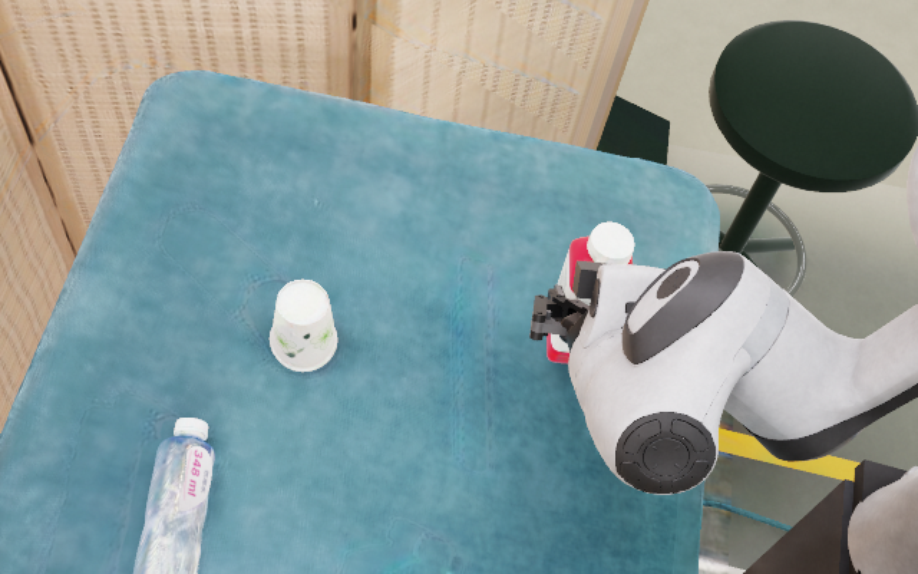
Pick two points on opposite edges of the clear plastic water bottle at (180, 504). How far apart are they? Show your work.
Real size: about 5.4 cm
Opposite edges: (147, 499), (206, 508)
Size in the image = sqrt((206 - 147)^2 + (508 - 499)^2) = 60 px
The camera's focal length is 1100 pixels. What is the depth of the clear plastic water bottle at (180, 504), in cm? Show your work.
Distance = focal length * real size / size in the image = 1100 * 5.4 / 60 = 99.0 cm
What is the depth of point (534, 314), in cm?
98.2
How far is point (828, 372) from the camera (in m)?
0.78
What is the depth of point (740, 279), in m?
0.77
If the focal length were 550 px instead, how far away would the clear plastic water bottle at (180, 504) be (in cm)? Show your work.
Distance = focal length * real size / size in the image = 550 * 5.4 / 60 = 49.5 cm
